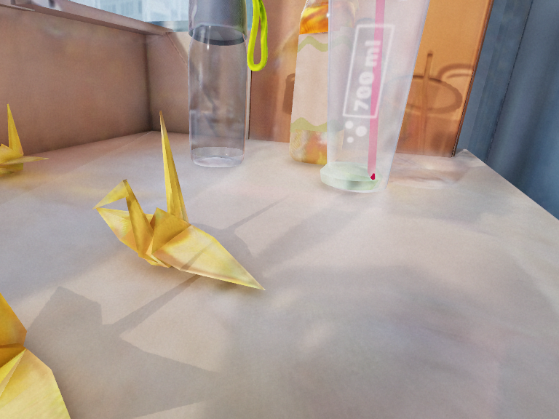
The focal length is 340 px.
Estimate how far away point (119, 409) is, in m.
0.10
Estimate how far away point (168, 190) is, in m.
0.18
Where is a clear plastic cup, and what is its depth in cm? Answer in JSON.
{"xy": [357, 122], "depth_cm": 28.7}
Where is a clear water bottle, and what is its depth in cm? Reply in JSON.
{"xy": [225, 104], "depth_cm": 36.1}
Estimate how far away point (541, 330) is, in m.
0.14
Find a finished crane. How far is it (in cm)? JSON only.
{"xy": [169, 237], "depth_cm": 17.9}
